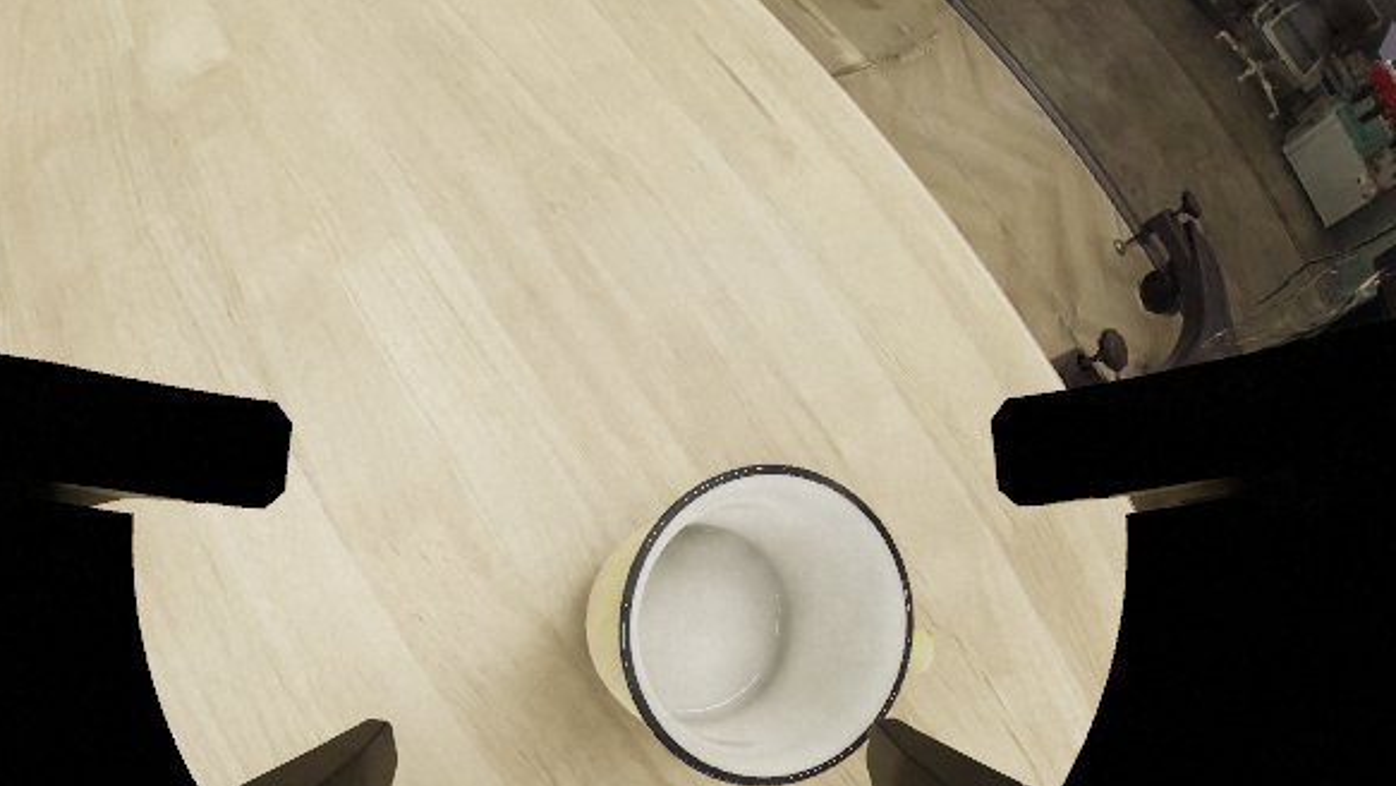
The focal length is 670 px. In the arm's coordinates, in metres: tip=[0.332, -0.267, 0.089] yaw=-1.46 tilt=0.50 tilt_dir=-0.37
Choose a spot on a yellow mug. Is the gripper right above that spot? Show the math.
Yellow mug: at (721, 674)
Going straight down, the gripper lands at: (537, 676)
Offset right in the image ≈ 0.071 m
Offset up in the image ≈ -0.001 m
Image right, in the arm's axes = (cos(yaw), sin(yaw)) = (cos(-1.46), sin(-1.46)) = (0.111, -0.994)
Image up, in the arm's axes = (-sin(yaw), cos(yaw)) = (0.994, 0.111)
Move = offset right * image right + offset up * image up = 0.071 * (0.111, -0.994) + (-0.001) * (0.994, 0.111) = (0.007, -0.071) m
Goal = tip + move = (0.332, -0.267) + (0.007, -0.071) = (0.339, -0.338) m
Length of the move = sqrt(0.007^2 + (-0.071)^2) = 0.071 m
Lined up (within 0.02 m)? 0.071 >= 0.02, so no
